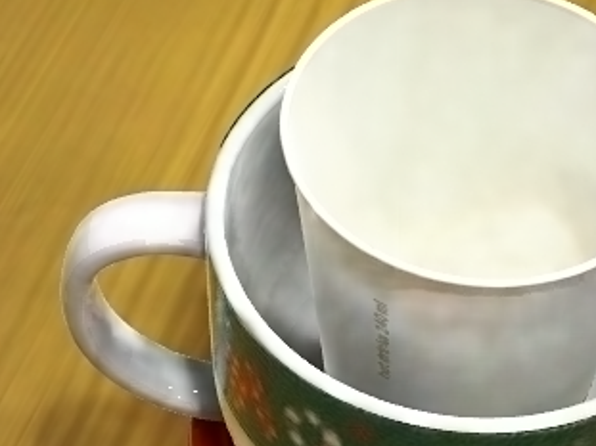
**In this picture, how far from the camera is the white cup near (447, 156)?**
about 63.5cm

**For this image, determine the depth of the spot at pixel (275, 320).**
about 66.2cm

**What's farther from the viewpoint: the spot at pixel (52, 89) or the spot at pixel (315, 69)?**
the spot at pixel (52, 89)

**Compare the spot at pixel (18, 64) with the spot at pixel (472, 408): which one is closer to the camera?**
the spot at pixel (472, 408)

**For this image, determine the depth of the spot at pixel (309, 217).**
about 57.1cm

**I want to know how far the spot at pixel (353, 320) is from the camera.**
about 58.3cm

